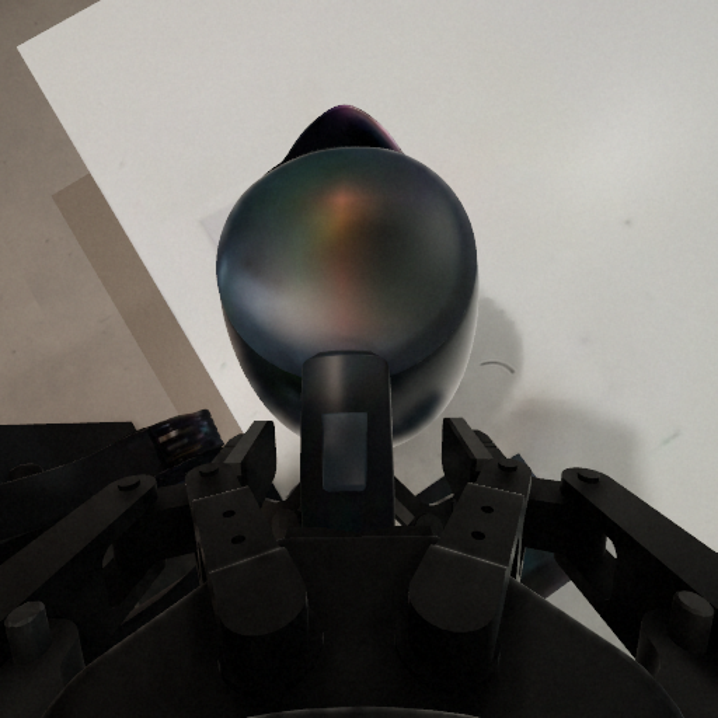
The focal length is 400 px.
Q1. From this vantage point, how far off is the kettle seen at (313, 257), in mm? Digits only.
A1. 159

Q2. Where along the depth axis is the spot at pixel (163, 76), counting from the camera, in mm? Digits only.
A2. 482

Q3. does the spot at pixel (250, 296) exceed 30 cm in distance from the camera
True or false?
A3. false

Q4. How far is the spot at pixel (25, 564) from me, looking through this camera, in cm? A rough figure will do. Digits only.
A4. 7

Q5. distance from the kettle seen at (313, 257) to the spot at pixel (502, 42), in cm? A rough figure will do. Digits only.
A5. 50

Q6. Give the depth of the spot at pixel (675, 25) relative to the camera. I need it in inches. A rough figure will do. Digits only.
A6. 19

